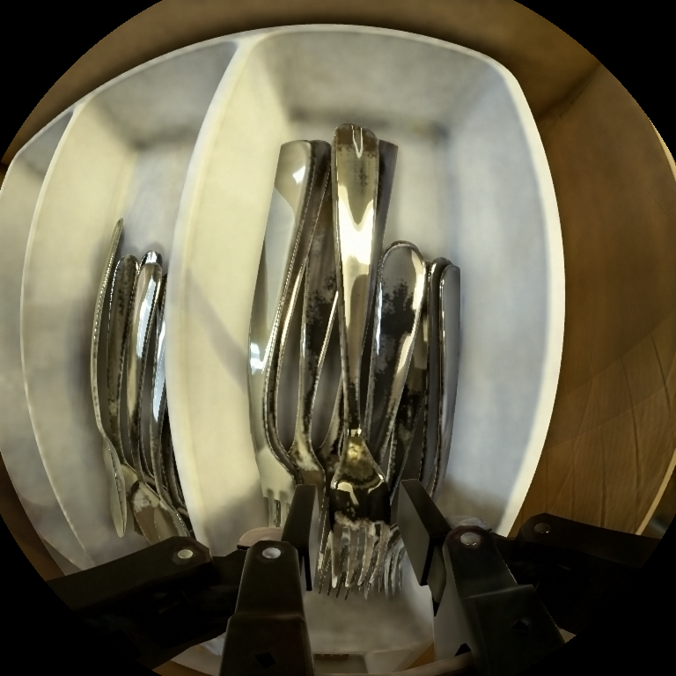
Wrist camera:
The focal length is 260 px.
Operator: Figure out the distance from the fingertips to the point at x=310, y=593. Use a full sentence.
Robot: The Euclidean distance from the gripper fingertips to the point at x=310, y=593 is 0.09 m.
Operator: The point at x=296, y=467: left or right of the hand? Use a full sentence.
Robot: To line up with the point at x=296, y=467, the gripper must shift left.
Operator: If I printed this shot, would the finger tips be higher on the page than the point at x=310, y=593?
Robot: Yes.
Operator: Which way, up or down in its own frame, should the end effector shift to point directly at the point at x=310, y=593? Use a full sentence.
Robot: In the tool frame, pointing straight at the point at x=310, y=593 requires the gripper to move down.
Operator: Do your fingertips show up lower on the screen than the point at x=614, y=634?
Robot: No.
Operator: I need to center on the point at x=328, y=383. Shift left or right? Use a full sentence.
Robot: To center on the point at x=328, y=383, the arm must translate left.
